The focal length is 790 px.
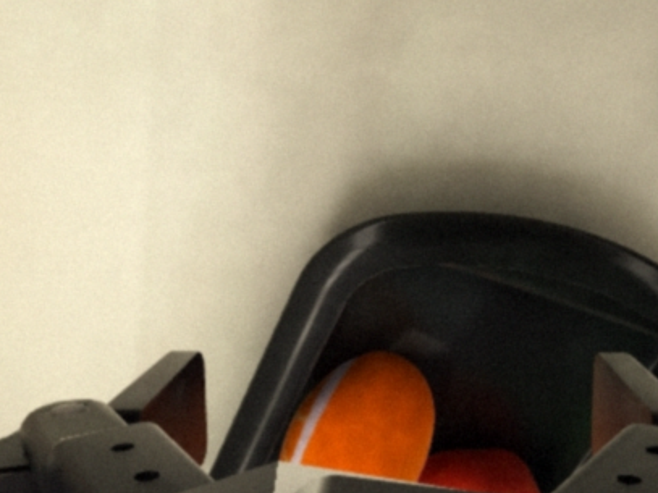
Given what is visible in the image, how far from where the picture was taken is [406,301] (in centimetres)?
25.7

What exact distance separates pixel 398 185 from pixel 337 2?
0.057 metres

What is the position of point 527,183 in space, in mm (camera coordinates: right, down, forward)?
(62, -20, 241)

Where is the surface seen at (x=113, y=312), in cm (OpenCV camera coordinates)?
(-6.8, 2.1, 25.9)

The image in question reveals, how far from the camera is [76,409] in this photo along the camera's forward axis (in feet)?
0.362

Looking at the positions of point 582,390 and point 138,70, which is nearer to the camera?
point 138,70

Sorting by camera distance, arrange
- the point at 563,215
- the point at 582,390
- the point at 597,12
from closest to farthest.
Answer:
1. the point at 597,12
2. the point at 563,215
3. the point at 582,390

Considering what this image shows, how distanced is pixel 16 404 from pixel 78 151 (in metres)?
0.097

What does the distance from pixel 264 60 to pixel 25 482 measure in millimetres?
143

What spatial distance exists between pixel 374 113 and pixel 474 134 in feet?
0.101

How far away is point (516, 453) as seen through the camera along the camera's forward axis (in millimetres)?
292

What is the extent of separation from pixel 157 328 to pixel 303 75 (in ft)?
0.319

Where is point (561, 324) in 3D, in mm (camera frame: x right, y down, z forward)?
(80, 27, 263)

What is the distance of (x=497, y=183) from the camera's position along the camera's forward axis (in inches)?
9.48

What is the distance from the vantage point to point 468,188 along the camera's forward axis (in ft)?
0.792

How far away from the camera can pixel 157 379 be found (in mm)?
134

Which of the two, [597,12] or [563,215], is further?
[563,215]

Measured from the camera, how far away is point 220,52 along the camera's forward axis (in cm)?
21.9

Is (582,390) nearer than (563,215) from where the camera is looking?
No

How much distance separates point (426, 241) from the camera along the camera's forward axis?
0.700ft

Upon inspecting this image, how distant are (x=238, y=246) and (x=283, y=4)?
75 millimetres

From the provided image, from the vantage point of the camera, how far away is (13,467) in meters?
0.106

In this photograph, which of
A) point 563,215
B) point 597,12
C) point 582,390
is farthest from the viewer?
point 582,390
